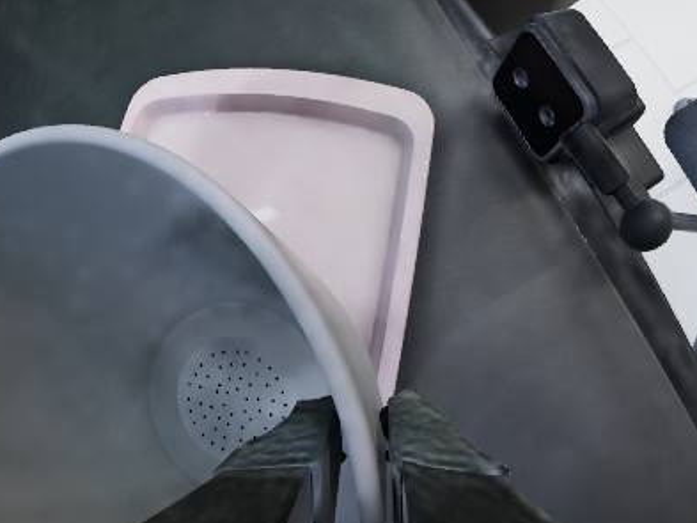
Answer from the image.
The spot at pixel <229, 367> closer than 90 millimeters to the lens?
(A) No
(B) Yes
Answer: A
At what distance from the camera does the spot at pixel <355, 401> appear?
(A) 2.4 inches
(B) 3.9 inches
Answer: A
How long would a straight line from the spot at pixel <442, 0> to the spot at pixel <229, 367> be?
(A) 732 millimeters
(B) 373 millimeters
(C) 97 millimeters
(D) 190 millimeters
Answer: D
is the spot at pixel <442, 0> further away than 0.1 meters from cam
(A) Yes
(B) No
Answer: A
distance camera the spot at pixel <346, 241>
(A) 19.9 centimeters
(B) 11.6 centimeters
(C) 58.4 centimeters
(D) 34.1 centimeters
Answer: A
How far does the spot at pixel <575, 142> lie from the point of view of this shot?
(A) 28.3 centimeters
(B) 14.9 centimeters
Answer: B
